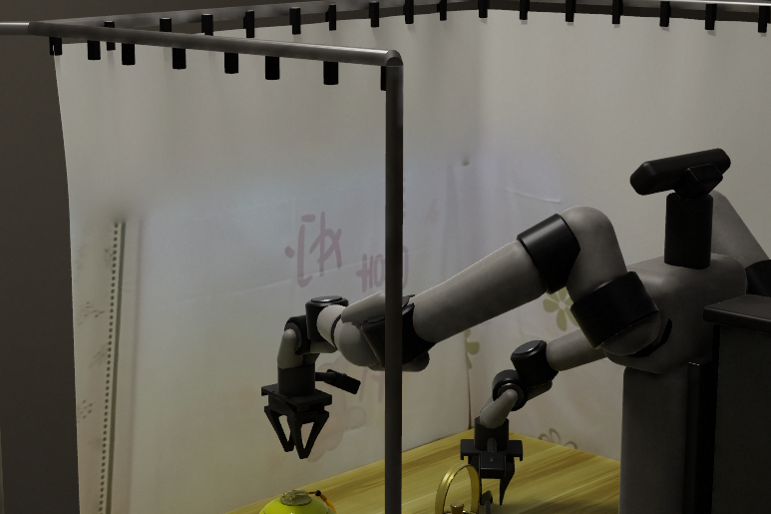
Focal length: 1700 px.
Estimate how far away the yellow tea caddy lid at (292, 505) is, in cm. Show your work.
True size ≈ 10.9 cm
Edge pixels: (266, 505), (333, 505)
Apparent size = 333 − 266 = 67 px
Depth = focal length × true size ÷ apparent size = 1700 × 10.9 ÷ 67 = 276.6 cm
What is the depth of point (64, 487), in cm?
391.1
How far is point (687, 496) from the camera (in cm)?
223.1
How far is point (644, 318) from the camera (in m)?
2.12
